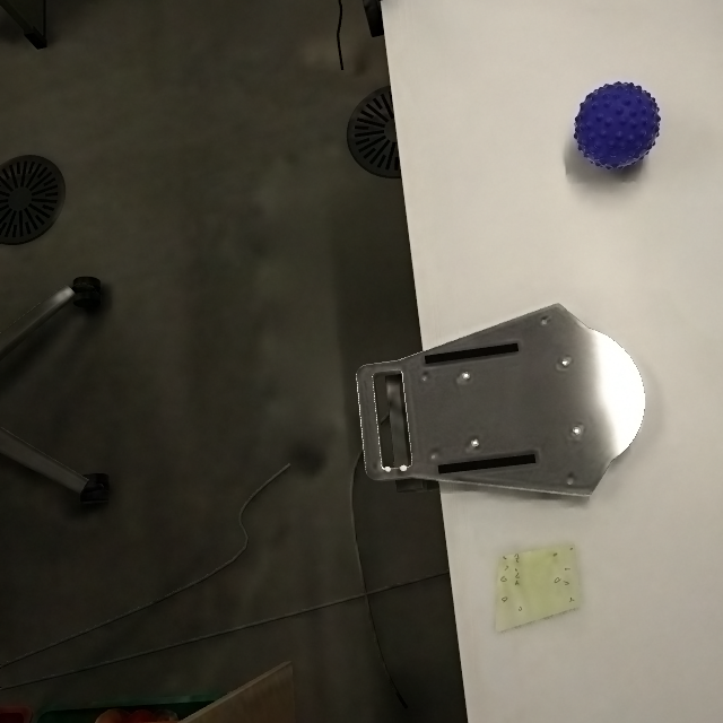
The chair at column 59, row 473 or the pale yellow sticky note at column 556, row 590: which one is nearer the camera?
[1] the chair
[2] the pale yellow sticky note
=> 2
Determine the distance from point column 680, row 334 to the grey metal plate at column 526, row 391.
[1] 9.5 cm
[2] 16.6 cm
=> 2
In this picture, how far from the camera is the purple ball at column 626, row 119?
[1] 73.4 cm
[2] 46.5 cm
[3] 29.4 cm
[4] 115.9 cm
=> 1
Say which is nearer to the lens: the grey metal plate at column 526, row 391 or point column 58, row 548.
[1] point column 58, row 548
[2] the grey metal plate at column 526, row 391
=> 2
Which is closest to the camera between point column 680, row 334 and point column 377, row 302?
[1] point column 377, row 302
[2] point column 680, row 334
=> 2
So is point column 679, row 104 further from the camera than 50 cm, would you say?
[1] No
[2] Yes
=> 2
